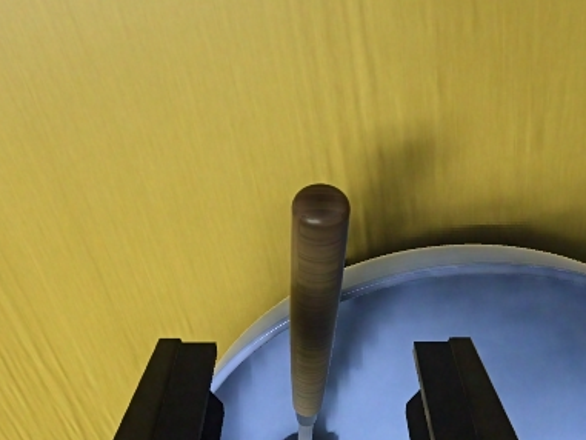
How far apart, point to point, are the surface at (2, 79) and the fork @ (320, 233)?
The vector from the surface at (2, 79) to the fork @ (320, 233) has a length of 116 millimetres.
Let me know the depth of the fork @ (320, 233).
The camera is separated from the fork @ (320, 233) by 136 millimetres.
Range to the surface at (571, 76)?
The surface at (571, 76) lies at roughly 183 millimetres from the camera.
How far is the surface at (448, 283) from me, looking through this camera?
From the viewpoint of this photo, the surface at (448, 283) is 213 millimetres away.
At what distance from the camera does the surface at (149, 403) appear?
Looking through the camera, the surface at (149, 403) is about 110 millimetres away.
